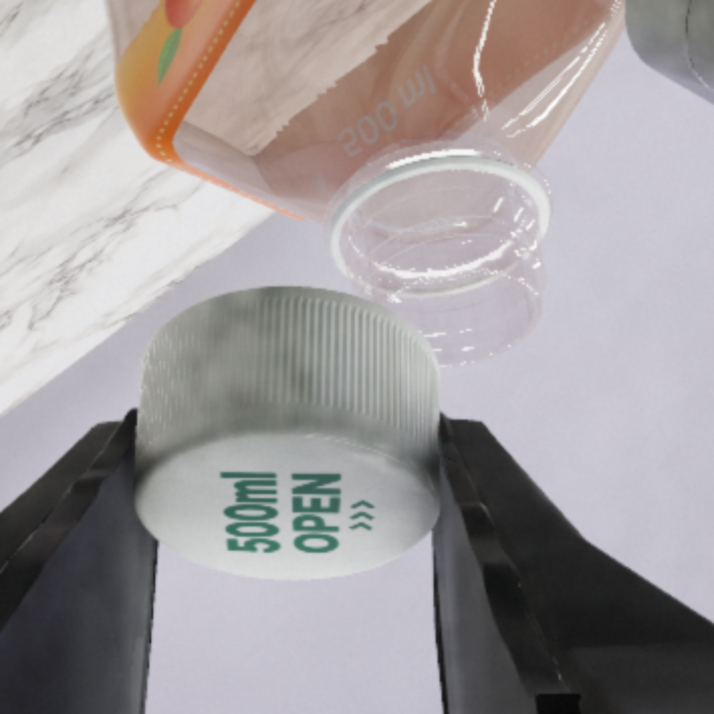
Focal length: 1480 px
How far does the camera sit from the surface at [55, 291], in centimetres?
Maybe 73.3 cm.

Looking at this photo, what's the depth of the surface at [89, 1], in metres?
Maybe 0.556 m.

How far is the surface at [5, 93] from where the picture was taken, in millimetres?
It's roughly 569 mm from the lens.

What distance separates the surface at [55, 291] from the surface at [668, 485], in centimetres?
It comes to 33.4 cm.

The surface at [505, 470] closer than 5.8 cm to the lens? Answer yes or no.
No.

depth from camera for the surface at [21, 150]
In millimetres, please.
Roughly 608 mm.

